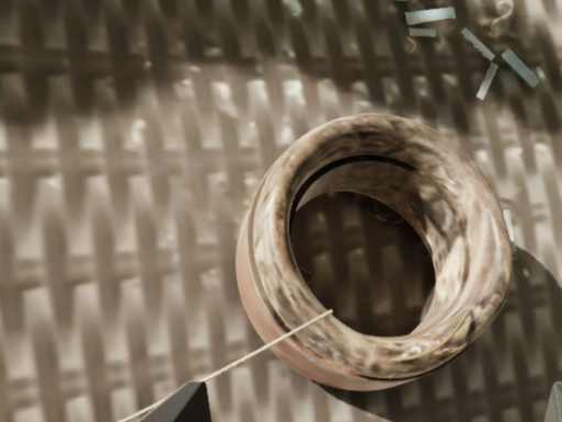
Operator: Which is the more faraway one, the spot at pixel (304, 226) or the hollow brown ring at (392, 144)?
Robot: The spot at pixel (304, 226)
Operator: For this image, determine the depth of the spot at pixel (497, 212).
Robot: 23.9 centimetres
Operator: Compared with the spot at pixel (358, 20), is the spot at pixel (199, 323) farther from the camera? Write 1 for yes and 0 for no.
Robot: 0
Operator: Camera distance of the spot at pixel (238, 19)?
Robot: 30.6 centimetres
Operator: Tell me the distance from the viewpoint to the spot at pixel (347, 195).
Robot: 30.0 centimetres
